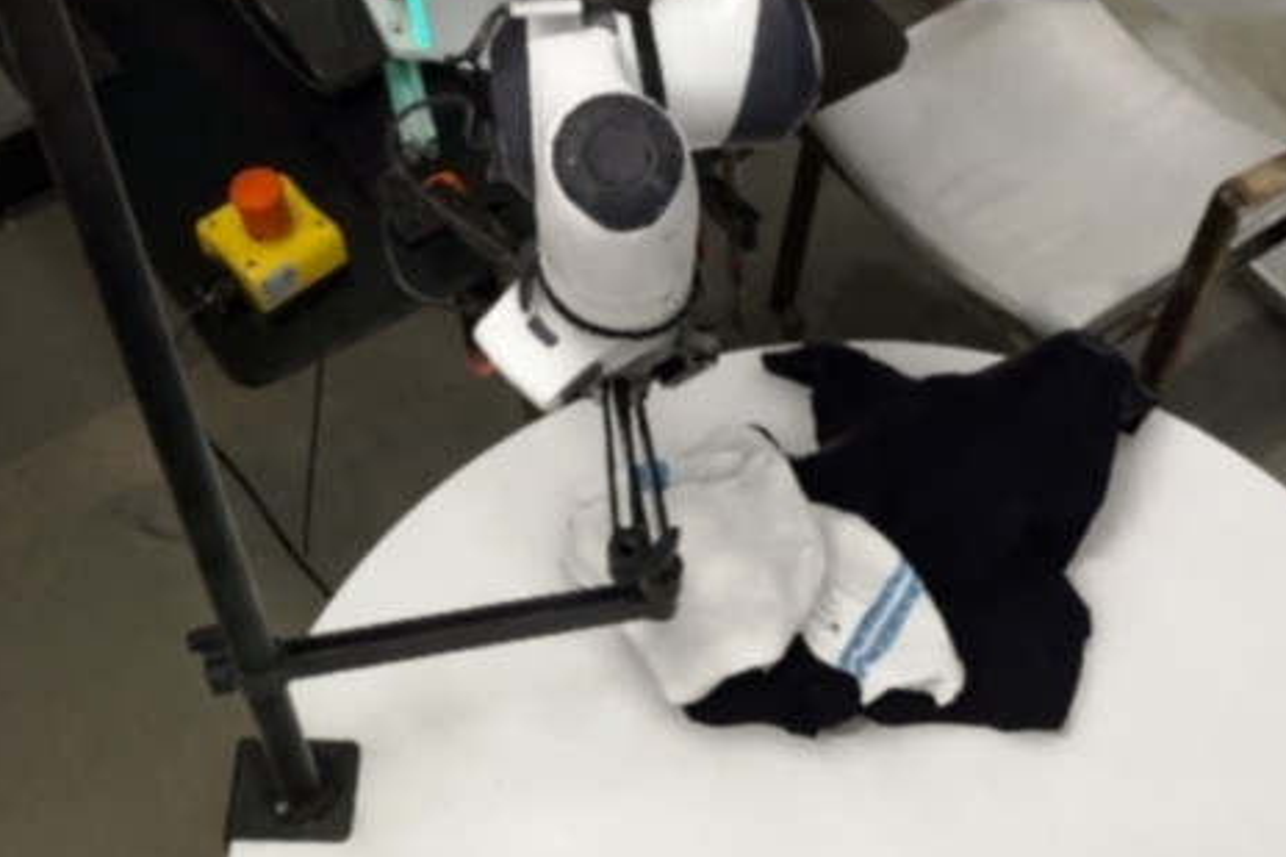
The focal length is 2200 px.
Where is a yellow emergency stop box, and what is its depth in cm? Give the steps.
Location: (275, 273)
Edges: (199, 301), (328, 219)
Size in pixels = √((328 − 199)² + (301 − 219)²) = 153 px
Real size ≈ 10.8 cm
Depth = focal length × real size ÷ size in pixels = 2200 × 10.8 ÷ 153 = 155.3 cm
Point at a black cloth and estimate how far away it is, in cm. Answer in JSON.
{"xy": [976, 453], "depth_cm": 163.7}
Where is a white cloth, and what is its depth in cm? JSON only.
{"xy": [785, 581], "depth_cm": 157.3}
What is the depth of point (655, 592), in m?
1.398
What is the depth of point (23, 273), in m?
2.647
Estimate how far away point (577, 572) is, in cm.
162.9
